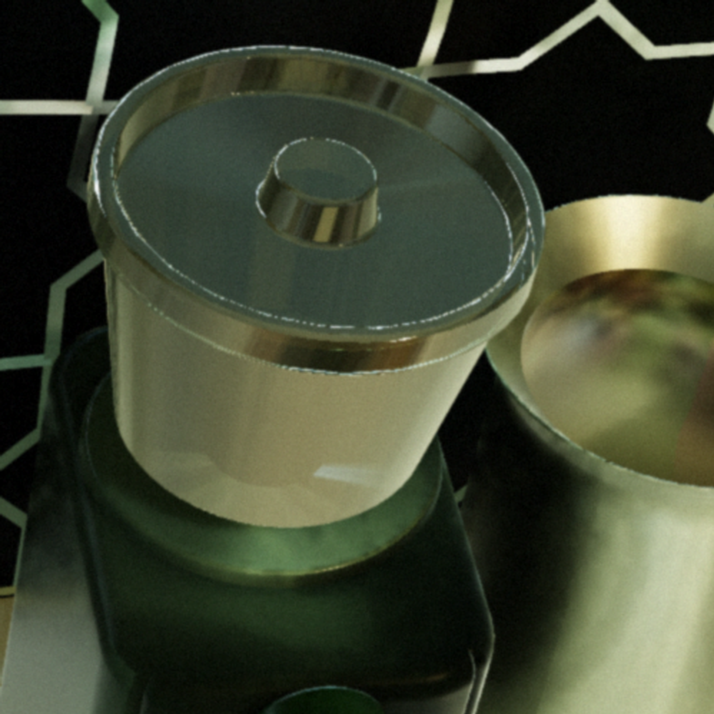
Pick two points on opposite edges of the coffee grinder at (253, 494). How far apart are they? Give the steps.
True size: about 12.9 cm
Opposite edges: (35, 461), (463, 526)
Size in pixels = sqrt((463 - 35)^2 + (526 - 461)^2) = 433 px
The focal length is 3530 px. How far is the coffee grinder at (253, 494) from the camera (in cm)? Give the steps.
Depth = focal length * true size / size in pixels = 3530 * 12.9 / 433 = 105.2 cm
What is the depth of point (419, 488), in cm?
102.3
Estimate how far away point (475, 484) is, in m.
1.116
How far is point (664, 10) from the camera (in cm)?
111.7
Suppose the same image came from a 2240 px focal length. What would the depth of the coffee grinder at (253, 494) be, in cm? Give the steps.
Depth = focal length * true size / size in pixels = 2240 * 12.9 / 433 = 66.7 cm
